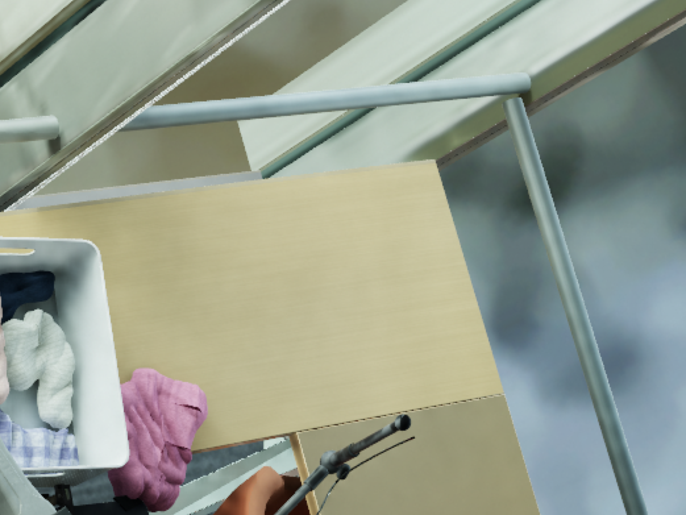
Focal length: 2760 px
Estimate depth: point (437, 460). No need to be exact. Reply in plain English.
4.9m or so.
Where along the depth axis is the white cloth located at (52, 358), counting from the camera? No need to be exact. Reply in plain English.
Estimated at 4.5m.
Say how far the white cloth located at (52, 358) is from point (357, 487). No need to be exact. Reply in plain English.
I'd say 0.6m.
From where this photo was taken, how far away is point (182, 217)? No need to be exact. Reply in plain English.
I'd say 4.8m.
